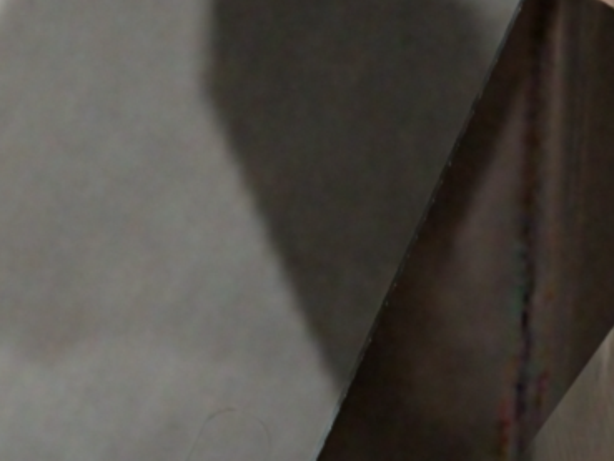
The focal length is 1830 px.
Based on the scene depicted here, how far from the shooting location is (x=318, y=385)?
9.92 inches

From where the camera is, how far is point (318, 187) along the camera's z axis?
265mm

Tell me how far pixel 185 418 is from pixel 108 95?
50 millimetres

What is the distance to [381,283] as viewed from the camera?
259 mm

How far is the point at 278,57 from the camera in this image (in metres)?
0.27

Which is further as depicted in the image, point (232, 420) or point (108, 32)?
point (108, 32)

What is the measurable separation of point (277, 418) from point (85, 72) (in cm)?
5.9

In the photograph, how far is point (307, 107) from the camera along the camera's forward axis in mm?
270

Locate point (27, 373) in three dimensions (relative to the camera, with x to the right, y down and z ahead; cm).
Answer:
(-3.8, 1.9, 24.8)

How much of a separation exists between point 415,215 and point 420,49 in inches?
1.10

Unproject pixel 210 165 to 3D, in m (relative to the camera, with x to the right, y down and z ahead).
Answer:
(-0.014, -0.009, 0.264)

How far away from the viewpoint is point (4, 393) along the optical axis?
0.25m

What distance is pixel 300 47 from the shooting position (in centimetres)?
27.4

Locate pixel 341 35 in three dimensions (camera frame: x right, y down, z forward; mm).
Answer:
(5, -29, 276)

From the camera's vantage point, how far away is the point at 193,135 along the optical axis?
0.27m

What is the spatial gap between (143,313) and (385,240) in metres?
0.04

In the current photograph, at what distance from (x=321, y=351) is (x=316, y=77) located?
1.72 inches

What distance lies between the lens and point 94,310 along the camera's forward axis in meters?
0.25
